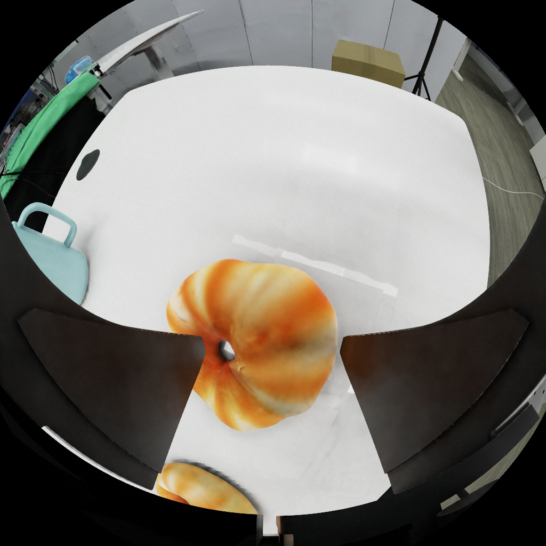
Question: 4 cm forward along the gripper axis — would that still leave it short of pixel (419, 195)?
Answer: Yes.

Question: Tell me the horizontal and vertical moves to align the end effector with pixel (419, 195). Measure in centimetres. Roughly is fine.
Answer: Right 12 cm and up 8 cm.

Question: Are the gripper and pixel (150, 285) aligned to within 4 cm?
Answer: No.

Question: Give the two-axis move, ignoring depth, that centers the gripper on pixel (406, 264). Measure in centimetres. Roughly is fine.
Answer: Right 10 cm and up 3 cm.

